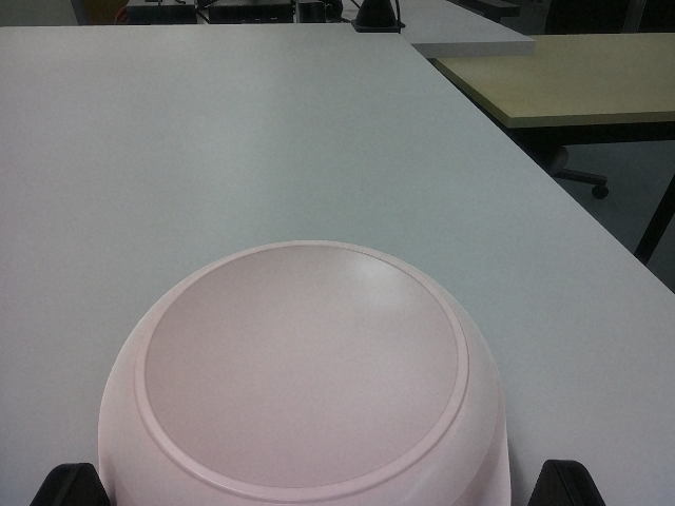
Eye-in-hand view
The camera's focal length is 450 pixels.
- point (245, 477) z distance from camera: 3.2 inches
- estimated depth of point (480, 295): 7.6 inches
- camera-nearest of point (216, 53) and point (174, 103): point (174, 103)
